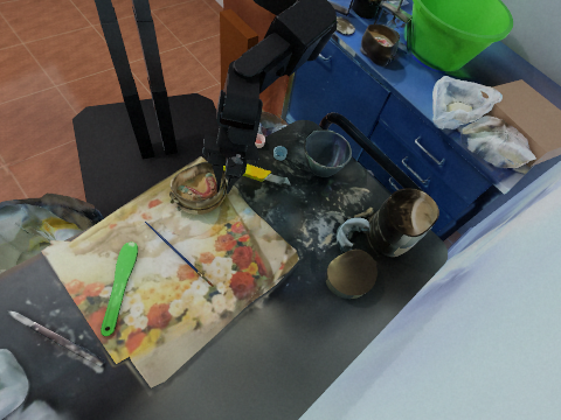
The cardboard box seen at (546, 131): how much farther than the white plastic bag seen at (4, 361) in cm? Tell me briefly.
36.9cm, approximately.
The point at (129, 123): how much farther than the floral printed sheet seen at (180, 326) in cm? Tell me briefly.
102.5cm, approximately.
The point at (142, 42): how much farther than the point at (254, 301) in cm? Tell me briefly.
45.9cm, approximately.
